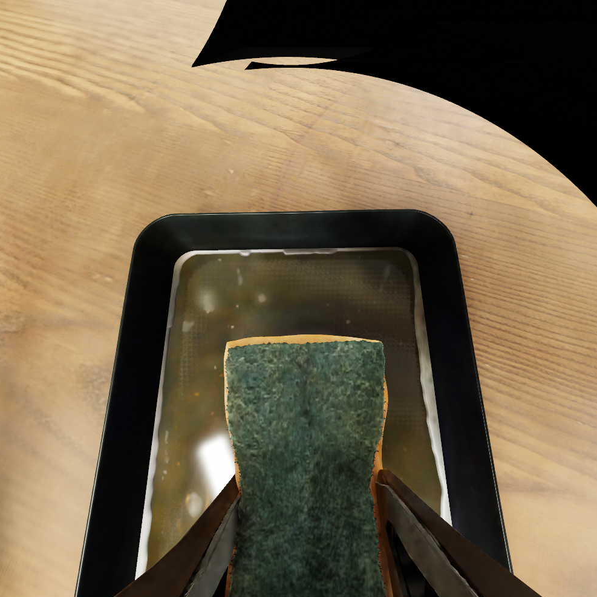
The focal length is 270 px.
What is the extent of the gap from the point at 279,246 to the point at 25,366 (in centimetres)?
19.4

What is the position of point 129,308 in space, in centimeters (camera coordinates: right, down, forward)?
(-9.4, 0.5, 14.7)

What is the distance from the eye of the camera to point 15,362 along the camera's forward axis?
18.3 centimetres

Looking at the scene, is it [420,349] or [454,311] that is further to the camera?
[420,349]

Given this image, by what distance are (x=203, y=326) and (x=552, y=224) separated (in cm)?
26.2

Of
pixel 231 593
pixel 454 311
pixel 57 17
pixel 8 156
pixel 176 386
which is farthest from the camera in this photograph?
pixel 57 17

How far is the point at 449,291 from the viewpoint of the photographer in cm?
15.2

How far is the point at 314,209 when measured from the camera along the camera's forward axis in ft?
0.68

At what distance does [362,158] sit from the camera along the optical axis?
217 mm

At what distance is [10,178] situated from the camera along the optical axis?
0.728 ft

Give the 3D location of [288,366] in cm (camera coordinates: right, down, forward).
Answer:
(-0.3, 2.0, 8.0)

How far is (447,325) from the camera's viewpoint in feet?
0.50

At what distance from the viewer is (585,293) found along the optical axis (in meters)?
0.18

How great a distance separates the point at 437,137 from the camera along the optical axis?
220mm

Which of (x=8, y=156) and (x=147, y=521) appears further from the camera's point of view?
(x=8, y=156)

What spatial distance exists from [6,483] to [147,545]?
0.10 m

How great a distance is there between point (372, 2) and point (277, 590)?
0.323 feet

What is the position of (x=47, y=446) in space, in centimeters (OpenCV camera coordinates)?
(-16.0, 9.4, 16.9)

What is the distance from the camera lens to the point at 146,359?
6.19 inches

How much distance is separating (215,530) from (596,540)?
22.0cm

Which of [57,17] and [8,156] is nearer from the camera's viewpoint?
[8,156]

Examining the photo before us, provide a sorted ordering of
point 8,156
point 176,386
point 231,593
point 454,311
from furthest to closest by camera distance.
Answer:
point 8,156 > point 176,386 > point 454,311 > point 231,593

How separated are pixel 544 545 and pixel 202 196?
0.31 meters
